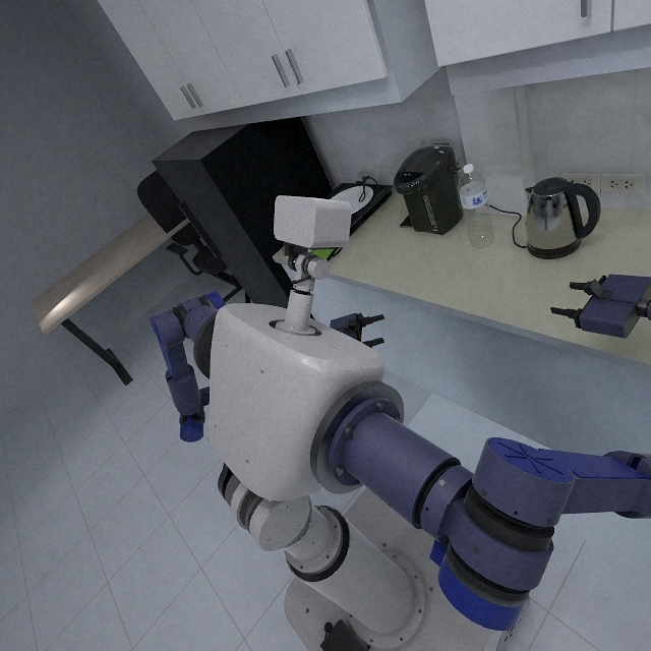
<question>What's the distance to the clear water bottle seen at (x=474, y=185) from the camera position?
A. 1.4 feet
B. 4.4 feet
C. 2.4 feet</question>
<answer>B</answer>
<question>Depth to the black thermo pot seen at (x=432, y=210), please.
A. 3.5 feet
B. 5.2 feet
C. 7.6 feet
D. 2.4 feet</question>
<answer>B</answer>
<question>How much deeper does pixel (x=149, y=569) sit in the image than pixel (x=306, y=19)?
A. 2.7 feet
B. 1.3 feet
C. 1.9 feet</question>
<answer>A</answer>
